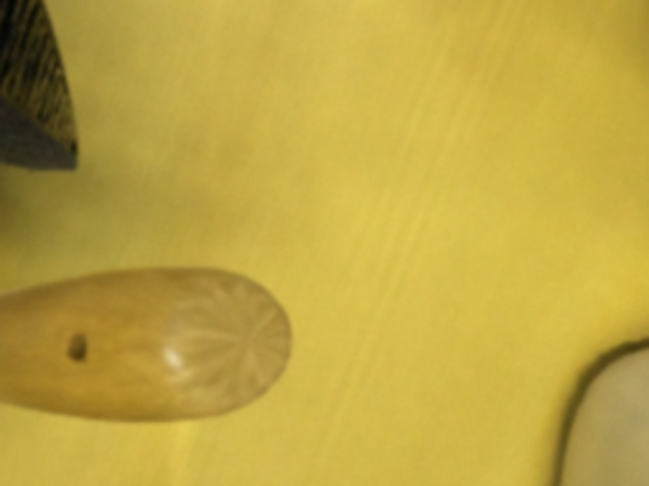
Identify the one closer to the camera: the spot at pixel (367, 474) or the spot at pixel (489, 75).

spot at pixel (489, 75)

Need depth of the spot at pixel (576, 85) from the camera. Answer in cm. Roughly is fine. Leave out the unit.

38

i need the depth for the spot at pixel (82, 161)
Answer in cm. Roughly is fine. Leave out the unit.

35

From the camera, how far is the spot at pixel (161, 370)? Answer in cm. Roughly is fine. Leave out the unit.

18

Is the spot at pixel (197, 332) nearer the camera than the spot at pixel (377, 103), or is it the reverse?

spot at pixel (197, 332)

